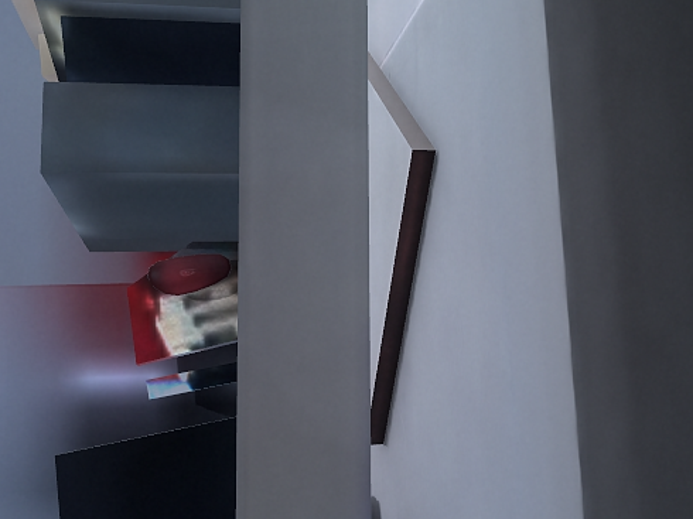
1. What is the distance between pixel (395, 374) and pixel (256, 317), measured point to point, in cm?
41.0 cm
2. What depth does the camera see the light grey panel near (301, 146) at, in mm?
76 mm
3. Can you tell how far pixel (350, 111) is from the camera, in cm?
7.7 cm
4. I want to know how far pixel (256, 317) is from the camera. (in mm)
74 mm
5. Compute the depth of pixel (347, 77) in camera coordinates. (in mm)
77 mm
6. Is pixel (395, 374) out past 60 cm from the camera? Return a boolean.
False
